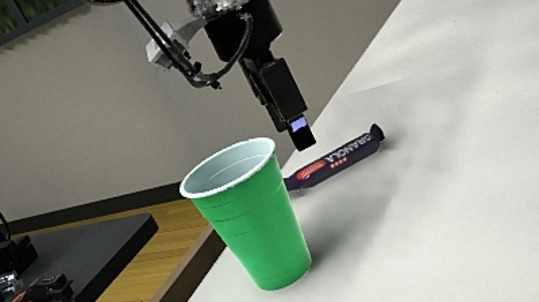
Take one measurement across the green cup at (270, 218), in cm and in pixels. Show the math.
Real size ≈ 13.5 cm
Endpoints: (216, 153), (309, 266)
Size in pixels = sqrt((309 - 216)^2 + (266 - 153)^2) = 146 px
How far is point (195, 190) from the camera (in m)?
0.572
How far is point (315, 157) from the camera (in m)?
0.794
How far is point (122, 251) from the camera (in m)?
0.852
